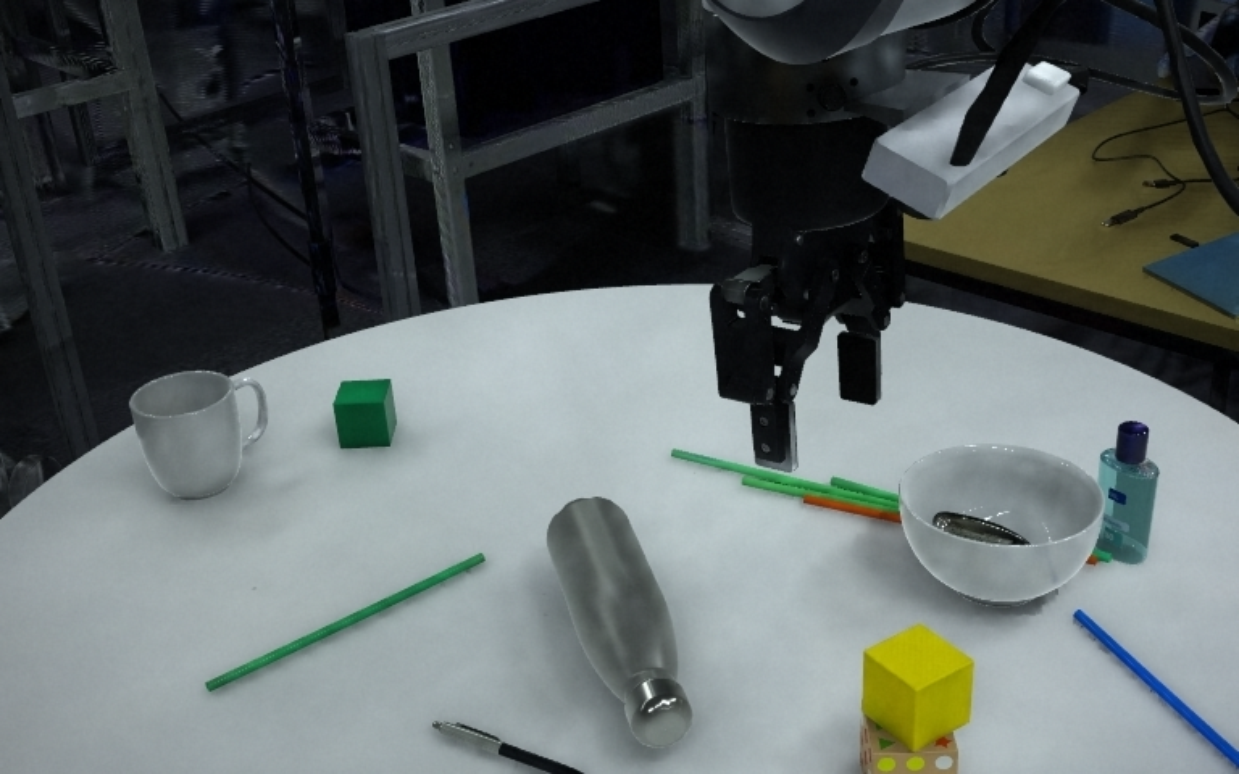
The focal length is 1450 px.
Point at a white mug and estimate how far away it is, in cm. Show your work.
Position in the image: (181, 444)
Endpoints: (190, 371), (220, 493)
Apparent size = sqrt((220 - 190)**2 + (493 - 371)**2) = 126 px
Physical size ~ 11.9 cm
Distance = focal length * physical size / apparent size = 1450 * 11.9 / 126 = 136.9 cm
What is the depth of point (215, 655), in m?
1.124
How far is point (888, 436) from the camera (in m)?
1.367
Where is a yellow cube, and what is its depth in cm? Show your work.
Position in the image: (909, 699)
Endpoints: (869, 647), (965, 723)
Apparent size = sqrt((965 - 869)**2 + (723 - 647)**2) = 122 px
Physical size ~ 7.8 cm
Distance = focal length * physical size / apparent size = 1450 * 7.8 / 122 = 92.7 cm
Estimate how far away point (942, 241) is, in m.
1.781
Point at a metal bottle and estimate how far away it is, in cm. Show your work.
Position in the image: (596, 592)
Endpoints: (569, 613), (654, 578)
Apparent size = sqrt((654 - 569)**2 + (613 - 578)**2) = 92 px
Physical size ~ 6.8 cm
Distance = focal length * physical size / apparent size = 1450 * 6.8 / 92 = 107.2 cm
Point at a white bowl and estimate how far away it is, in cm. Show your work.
Position in the image: (994, 578)
Endpoints: (902, 524), (1101, 524)
Apparent size = 1101 - 902 = 199 px
Physical size ~ 14.5 cm
Distance = focal length * physical size / apparent size = 1450 * 14.5 / 199 = 105.7 cm
